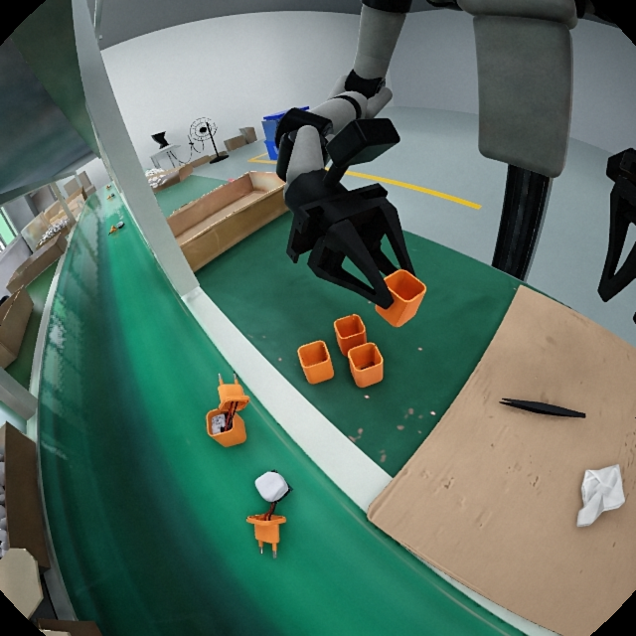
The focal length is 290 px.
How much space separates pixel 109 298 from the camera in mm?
586

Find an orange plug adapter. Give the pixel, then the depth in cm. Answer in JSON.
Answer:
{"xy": [225, 431], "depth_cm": 26.8}

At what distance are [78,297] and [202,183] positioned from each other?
72.8cm

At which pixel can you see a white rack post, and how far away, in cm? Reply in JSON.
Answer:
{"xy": [130, 183], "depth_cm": 34.6}

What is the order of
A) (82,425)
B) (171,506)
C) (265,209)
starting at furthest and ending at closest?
(265,209) → (82,425) → (171,506)

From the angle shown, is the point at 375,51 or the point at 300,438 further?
the point at 375,51

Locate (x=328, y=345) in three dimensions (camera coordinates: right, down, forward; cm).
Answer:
(1.3, 3.4, 36.2)

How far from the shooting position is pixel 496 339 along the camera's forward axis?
311 mm

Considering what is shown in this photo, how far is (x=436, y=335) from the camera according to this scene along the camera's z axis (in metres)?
0.34

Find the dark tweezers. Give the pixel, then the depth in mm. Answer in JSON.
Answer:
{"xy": [529, 406], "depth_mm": 234}

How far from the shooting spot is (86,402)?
367mm

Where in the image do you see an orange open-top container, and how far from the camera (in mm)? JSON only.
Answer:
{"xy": [407, 292], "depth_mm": 255}

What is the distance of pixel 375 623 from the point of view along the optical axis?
0.14m

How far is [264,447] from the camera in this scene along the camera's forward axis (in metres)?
0.29

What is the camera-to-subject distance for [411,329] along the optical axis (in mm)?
354

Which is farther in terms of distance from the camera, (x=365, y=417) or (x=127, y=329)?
(x=127, y=329)

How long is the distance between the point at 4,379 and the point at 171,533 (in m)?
0.46

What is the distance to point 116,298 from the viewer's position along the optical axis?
57.6 centimetres

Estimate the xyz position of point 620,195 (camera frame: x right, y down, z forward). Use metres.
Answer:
(0.200, -0.081, 0.102)

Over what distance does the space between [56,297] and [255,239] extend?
0.79m

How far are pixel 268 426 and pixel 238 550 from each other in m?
0.14

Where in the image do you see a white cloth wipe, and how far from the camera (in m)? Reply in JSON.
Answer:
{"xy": [593, 489], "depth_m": 0.151}
